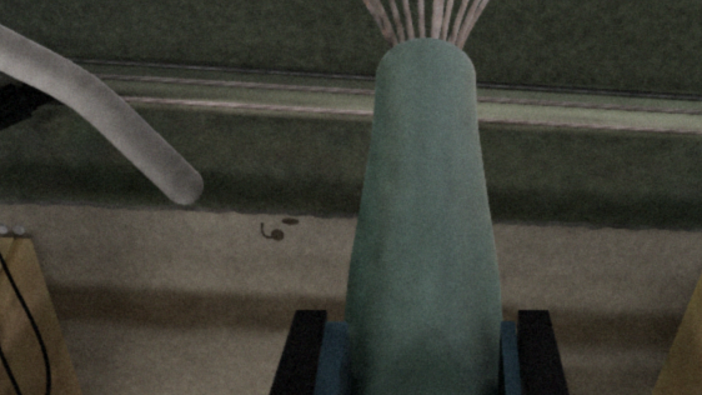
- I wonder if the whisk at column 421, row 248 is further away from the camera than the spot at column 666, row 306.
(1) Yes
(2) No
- 2
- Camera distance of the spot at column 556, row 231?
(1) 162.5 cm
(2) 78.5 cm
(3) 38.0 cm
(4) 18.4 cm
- 1
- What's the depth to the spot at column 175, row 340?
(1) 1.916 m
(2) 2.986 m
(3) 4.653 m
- 1
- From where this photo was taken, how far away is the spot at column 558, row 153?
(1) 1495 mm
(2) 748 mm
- 1
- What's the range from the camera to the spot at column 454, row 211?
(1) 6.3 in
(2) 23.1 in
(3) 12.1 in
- 1
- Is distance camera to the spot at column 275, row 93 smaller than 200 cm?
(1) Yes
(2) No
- 1
